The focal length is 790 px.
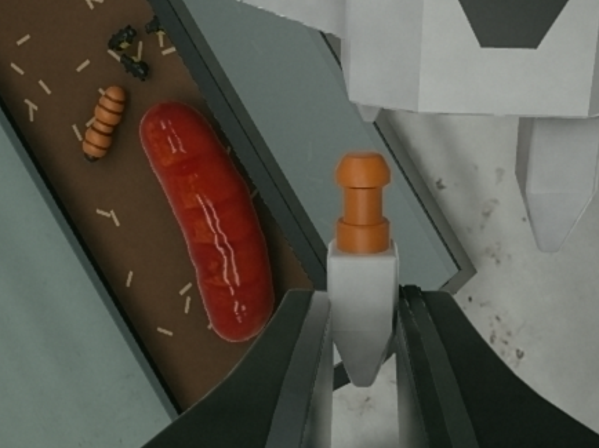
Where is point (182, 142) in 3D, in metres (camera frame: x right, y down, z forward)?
(-0.042, -0.029, 0.296)

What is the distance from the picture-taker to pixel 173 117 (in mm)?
298

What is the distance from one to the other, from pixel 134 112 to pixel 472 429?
0.28 m

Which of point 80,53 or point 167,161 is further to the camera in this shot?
point 80,53

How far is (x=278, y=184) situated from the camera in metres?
0.19

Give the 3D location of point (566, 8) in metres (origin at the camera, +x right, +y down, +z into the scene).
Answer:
(0.027, -0.022, 0.080)

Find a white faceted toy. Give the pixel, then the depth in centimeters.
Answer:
(533,6), 8.0 centimeters

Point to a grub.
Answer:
[109,108]

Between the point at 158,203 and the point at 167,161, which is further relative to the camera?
the point at 158,203

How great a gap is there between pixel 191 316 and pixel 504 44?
0.27 metres

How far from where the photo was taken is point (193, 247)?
0.982 feet

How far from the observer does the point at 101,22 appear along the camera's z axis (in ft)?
1.09

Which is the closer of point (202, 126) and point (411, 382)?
point (411, 382)

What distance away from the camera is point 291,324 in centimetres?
9.2

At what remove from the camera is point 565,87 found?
0.270 feet

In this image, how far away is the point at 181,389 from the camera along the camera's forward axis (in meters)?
0.34

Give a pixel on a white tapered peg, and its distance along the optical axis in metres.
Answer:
(367, 257), 0.098 metres

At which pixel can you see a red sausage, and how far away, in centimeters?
(239, 287), 29.6 centimeters

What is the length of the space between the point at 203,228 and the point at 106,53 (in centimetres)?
9.1

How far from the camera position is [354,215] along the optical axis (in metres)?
0.10

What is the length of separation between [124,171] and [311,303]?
0.25 meters
